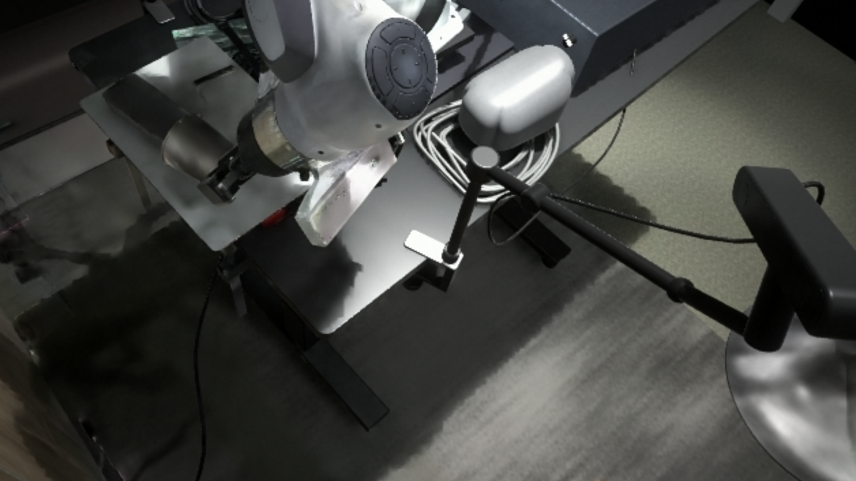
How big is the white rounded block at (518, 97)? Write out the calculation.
Real span ≈ 16.8 cm
Opposite edges: (462, 126), (573, 70)
Span in pixels = √((573 - 462)² + (126 - 70)²) = 124 px
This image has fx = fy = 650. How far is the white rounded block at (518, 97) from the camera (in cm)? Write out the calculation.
Distance = focal length · real span / span in pixels = 650 · 16.8 / 124 = 88.1 cm
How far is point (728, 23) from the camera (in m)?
1.167
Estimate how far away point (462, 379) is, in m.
1.720
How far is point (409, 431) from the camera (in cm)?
163.3
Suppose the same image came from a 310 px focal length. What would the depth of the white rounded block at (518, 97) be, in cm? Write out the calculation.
Distance = focal length · real span / span in pixels = 310 · 16.8 / 124 = 42.0 cm
